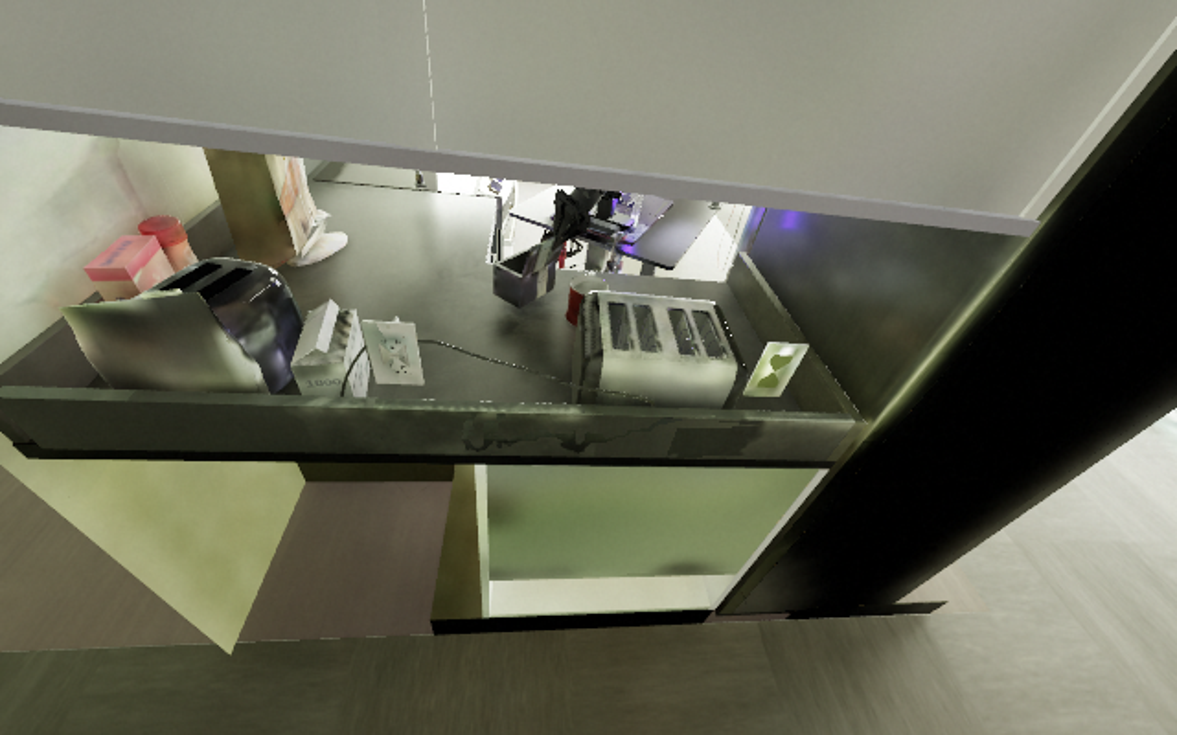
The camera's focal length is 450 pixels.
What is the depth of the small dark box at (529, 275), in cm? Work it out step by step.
True span ≈ 16.8 cm
Opposite edges: (493, 291), (557, 263)
Apparent span = √((557 - 493)² + (291 - 263)²) = 70 px
Depth = focal length · true span / apparent span = 450 · 16.8 / 70 = 108.0 cm
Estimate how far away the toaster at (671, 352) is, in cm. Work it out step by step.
True span ≈ 29.5 cm
Opposite edges: (574, 343), (742, 359)
Apparent span = √((742 - 574)² + (359 - 343)²) = 169 px
Depth = focal length · true span / apparent span = 450 · 29.5 / 169 = 78.6 cm
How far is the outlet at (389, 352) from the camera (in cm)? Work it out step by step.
True span ≈ 6.5 cm
Opposite edges: (369, 356), (417, 348)
Apparent span = √((417 - 369)² + (356 - 348)²) = 49 px
Depth = focal length · true span / apparent span = 450 · 6.5 / 49 = 59.7 cm
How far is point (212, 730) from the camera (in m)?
1.093
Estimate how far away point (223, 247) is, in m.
1.089
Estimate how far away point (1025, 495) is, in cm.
103.4
